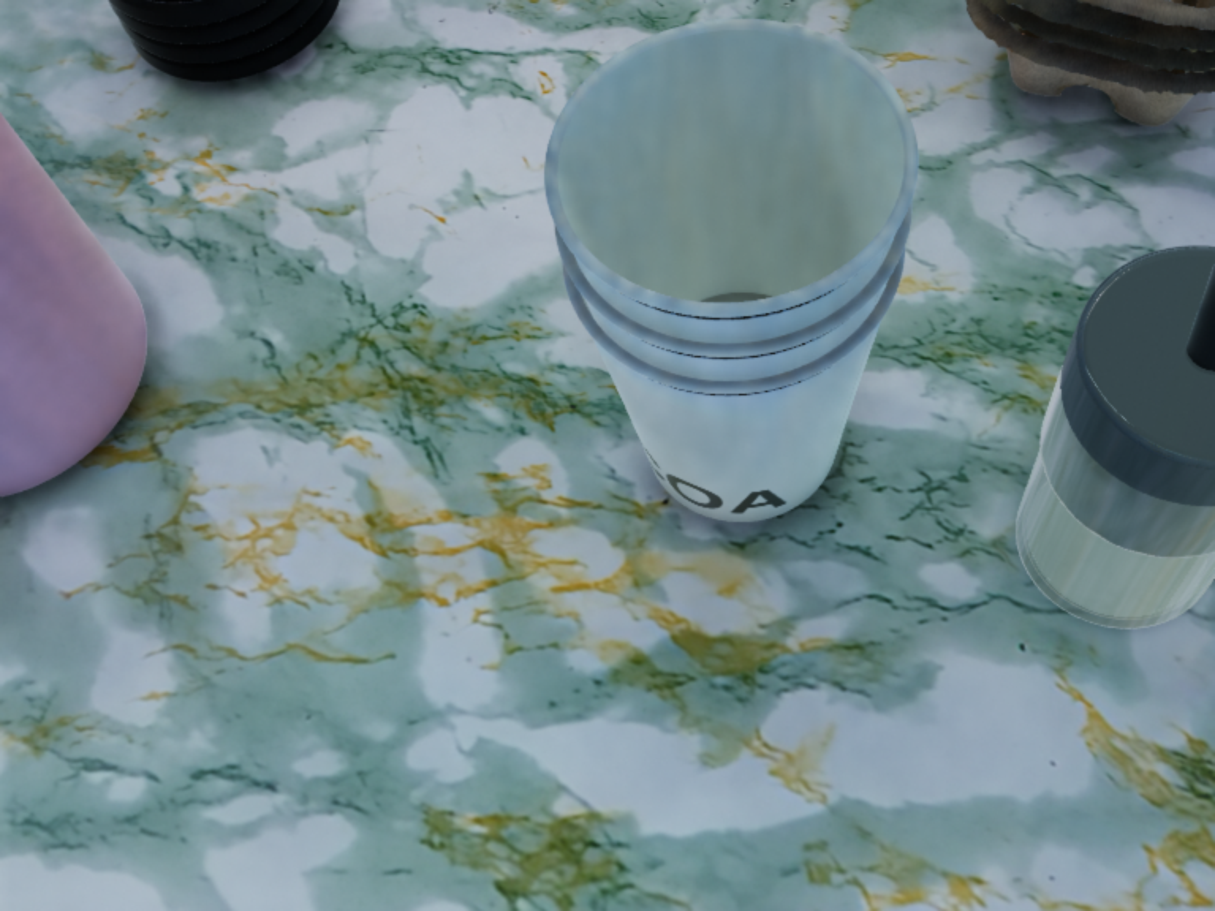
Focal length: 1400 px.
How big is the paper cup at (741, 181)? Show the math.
Actual span ≈ 8.7 cm
Edges: (544, 181), (915, 181)
Span in the image = 915 - 544 = 371 px
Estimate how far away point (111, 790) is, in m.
0.425
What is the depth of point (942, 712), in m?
0.408
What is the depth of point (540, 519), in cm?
45.1
